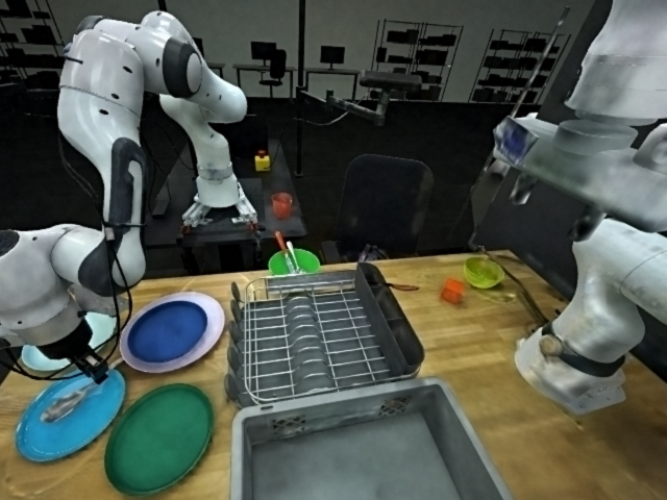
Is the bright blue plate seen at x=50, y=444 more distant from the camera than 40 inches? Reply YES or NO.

NO

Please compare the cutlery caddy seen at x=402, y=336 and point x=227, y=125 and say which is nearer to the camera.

The cutlery caddy seen at x=402, y=336 is the nearer one.

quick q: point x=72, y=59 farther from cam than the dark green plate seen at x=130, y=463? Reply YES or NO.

NO

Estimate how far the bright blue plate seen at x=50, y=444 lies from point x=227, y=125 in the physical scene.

Estimated: 54.5 inches.

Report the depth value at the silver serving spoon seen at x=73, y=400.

Roughly 21.0 inches from the viewpoint.

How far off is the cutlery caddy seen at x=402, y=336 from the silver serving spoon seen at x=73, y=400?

Just about 27.8 inches.

